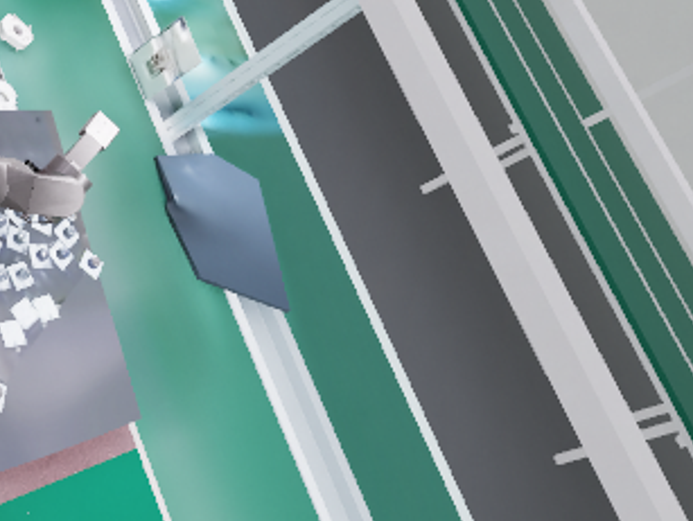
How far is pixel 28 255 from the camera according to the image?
148.8 cm

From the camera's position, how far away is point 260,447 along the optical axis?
6.139ft

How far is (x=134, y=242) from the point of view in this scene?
5.924 feet

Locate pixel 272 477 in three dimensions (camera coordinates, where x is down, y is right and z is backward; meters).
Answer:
(0.428, -0.153, -1.864)

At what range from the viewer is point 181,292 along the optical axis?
1864mm

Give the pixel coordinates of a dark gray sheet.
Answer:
(64,400)

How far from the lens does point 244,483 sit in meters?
1.791

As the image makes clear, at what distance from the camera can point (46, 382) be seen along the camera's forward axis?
142.5cm

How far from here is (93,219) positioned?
1.735 metres

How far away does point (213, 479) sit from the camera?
1.726 m

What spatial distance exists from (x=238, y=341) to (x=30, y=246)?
576mm

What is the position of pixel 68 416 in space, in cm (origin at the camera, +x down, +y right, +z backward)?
(25.3, -44.3, -143.9)
